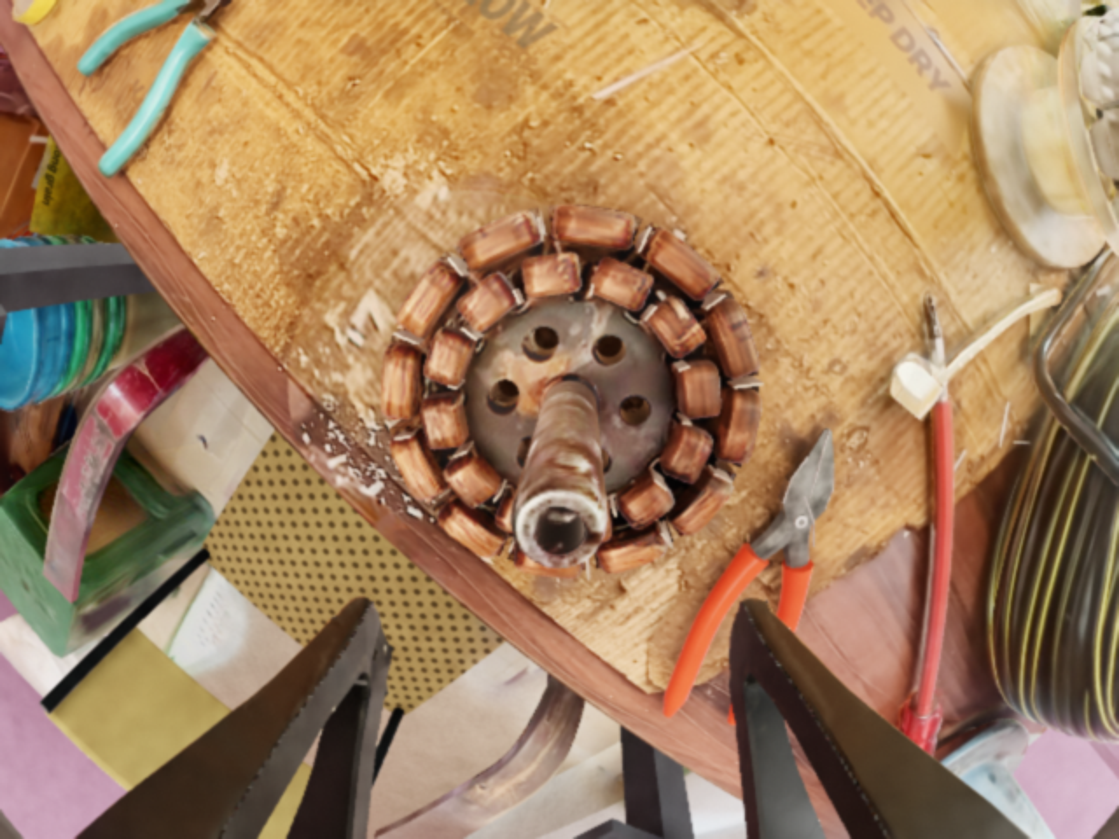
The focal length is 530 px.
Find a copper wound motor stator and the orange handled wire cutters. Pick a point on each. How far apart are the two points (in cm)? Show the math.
Copper wound motor stator: at (476, 450), depth ≈ 18.0 cm
Orange handled wire cutters: at (803, 478), depth ≈ 21.4 cm
Gap in the image plane ≈ 13.6 cm
Depth gap = 21.4 - 18.0 = 3.4 cm
Distance = sqrt(gap in the image plane^2 + depth gap^2) = sqrt(13.6^2 + 3.4^2) = 14.0 cm
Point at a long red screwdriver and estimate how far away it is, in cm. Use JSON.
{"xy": [917, 717], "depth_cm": 24.6}
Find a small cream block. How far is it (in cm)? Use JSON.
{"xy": [925, 392], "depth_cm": 19.8}
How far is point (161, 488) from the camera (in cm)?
107.2
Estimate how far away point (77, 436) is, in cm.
34.3
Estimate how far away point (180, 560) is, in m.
1.056
